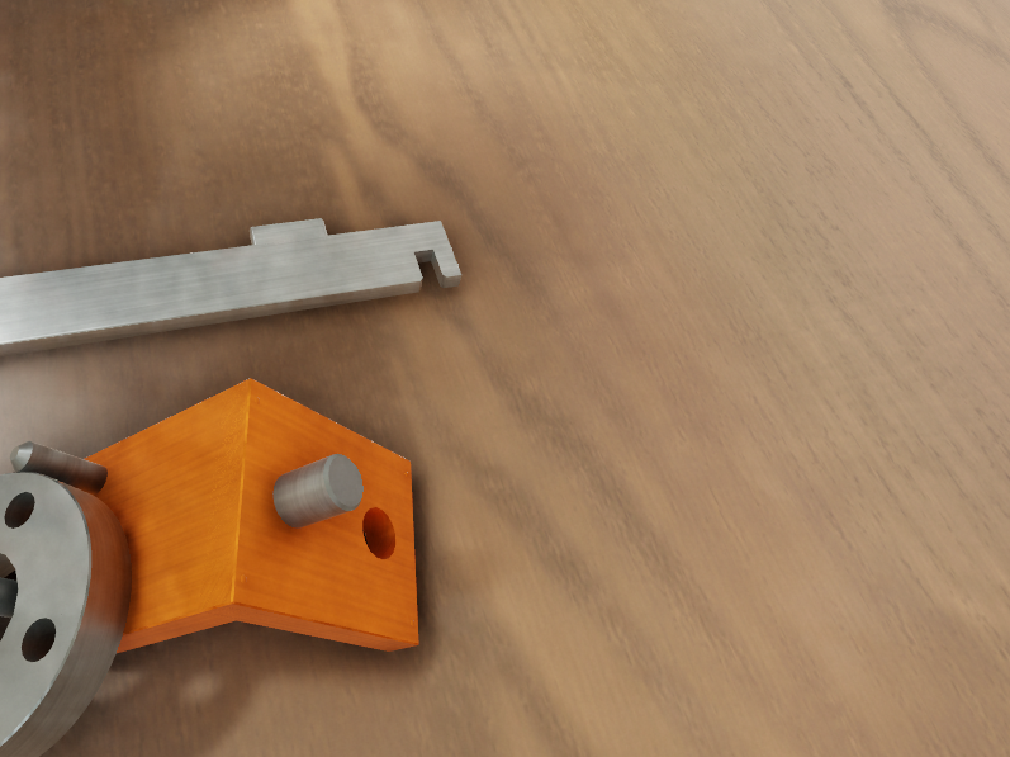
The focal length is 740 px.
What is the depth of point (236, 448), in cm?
12.6
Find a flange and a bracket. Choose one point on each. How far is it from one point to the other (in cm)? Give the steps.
Flange: pixel (18, 718), depth ≈ 11.2 cm
Bracket: pixel (251, 468), depth ≈ 12.5 cm
Difference in the image plane ≈ 4.8 cm
Depth difference = 12.5 - 11.2 = 1.3 cm
Distance = sqrt(difference in the image plane^2 + depth difference^2) = sqrt(4.8^2 + 1.3^2) = 5.0 cm
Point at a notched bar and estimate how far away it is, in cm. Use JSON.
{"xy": [269, 278], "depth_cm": 18.9}
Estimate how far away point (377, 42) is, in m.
0.255
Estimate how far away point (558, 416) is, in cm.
18.5
